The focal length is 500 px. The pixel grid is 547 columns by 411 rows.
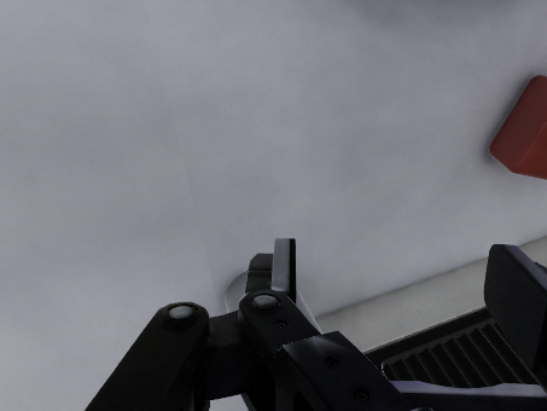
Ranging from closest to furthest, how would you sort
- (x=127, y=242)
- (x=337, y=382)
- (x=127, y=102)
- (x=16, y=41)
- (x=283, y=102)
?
1. (x=337, y=382)
2. (x=16, y=41)
3. (x=127, y=102)
4. (x=283, y=102)
5. (x=127, y=242)

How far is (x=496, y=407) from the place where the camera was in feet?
0.28

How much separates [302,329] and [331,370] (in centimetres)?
2.0

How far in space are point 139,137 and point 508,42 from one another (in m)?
0.24

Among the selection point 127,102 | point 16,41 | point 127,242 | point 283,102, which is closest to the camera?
point 16,41

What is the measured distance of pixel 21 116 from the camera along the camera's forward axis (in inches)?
9.87

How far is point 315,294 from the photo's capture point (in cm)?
40.3

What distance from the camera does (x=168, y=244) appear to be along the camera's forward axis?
32.7 cm

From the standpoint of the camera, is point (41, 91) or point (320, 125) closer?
point (41, 91)

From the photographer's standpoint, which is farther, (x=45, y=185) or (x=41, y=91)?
(x=45, y=185)

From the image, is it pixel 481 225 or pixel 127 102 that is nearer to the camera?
pixel 127 102

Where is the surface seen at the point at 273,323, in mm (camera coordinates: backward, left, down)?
(-106, 0, 25)

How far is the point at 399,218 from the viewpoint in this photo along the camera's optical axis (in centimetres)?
38.0

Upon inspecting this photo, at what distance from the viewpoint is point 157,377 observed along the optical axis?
0.09m

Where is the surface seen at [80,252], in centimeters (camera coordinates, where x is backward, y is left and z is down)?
(-30.9, 11.8, 2.8)

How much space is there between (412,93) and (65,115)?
20.4 centimetres

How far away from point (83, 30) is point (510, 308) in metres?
0.21

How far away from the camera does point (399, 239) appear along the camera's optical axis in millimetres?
395

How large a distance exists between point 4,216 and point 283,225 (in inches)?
6.66

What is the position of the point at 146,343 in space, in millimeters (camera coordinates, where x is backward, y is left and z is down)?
(-99, 25, 27)

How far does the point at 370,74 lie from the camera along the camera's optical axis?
0.972ft

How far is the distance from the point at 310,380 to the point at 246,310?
3.1cm

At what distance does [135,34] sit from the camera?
9.59 inches
